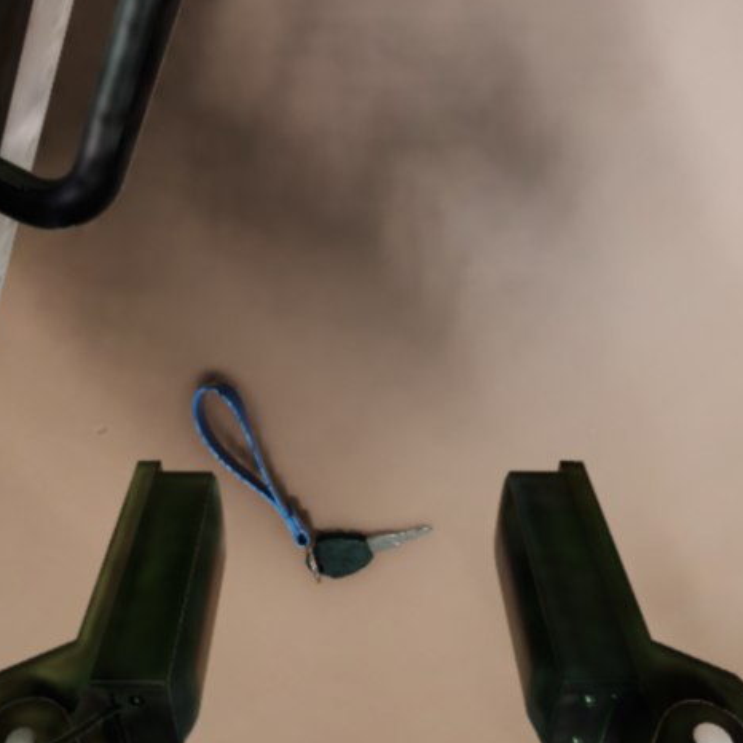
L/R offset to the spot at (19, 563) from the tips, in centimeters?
18.4 centimeters left or so.
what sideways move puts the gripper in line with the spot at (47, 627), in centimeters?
17.7 centimeters left, approximately.
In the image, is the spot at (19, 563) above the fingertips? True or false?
False.
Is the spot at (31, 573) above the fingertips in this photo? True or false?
False.
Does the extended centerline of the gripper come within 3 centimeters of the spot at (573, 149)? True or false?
False
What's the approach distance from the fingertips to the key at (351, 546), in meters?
0.139 meters or so.
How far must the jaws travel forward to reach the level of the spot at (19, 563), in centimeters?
Close to 17.1 centimeters.
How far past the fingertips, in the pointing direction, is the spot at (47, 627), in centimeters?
Around 16.5 centimeters to go.
